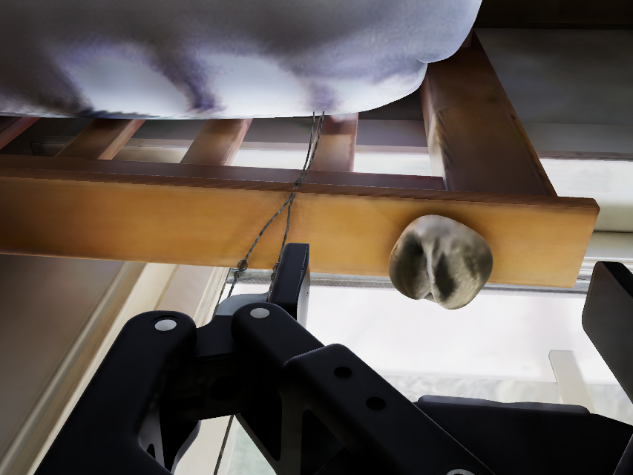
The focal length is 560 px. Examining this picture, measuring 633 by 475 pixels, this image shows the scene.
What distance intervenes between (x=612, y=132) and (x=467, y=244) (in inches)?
17.88

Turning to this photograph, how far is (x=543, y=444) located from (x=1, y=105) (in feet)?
1.680

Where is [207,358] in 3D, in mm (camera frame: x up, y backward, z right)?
(-24, -112, -22)

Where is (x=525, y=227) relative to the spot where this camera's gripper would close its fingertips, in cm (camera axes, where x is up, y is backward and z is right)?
(1.5, -17.8, 9.3)

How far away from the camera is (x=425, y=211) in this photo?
350 mm

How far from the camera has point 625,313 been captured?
136 millimetres

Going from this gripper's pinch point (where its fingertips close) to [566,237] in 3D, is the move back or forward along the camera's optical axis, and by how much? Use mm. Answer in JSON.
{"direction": "forward", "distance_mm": 180}

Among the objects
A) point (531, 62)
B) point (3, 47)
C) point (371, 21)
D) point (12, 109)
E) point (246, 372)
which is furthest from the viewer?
point (531, 62)

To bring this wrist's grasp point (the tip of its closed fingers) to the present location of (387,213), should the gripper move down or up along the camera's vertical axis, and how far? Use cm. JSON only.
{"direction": "up", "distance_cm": 2.4}

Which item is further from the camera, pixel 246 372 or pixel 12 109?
pixel 12 109

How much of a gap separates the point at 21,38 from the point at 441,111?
0.343 m

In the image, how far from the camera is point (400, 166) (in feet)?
1.895

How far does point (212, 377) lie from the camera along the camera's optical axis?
113mm

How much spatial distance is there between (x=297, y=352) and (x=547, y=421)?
0.146ft

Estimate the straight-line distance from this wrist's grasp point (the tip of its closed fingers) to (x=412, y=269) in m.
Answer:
0.169

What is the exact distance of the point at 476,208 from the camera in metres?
0.345

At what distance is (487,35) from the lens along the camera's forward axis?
3.526ft

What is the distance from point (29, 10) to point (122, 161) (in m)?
0.128

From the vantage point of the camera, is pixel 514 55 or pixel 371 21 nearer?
pixel 371 21

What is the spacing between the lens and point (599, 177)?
56.1 cm

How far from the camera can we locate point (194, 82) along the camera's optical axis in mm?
437

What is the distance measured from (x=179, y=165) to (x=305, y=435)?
352 millimetres

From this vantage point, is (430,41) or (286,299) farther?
(430,41)

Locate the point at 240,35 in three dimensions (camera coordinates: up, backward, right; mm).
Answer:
(147, -409, -55)

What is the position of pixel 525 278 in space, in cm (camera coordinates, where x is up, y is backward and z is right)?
(-2.8, -37.2, 14.0)

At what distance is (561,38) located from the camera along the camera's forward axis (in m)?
1.051

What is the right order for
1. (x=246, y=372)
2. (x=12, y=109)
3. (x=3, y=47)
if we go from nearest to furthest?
(x=246, y=372), (x=3, y=47), (x=12, y=109)
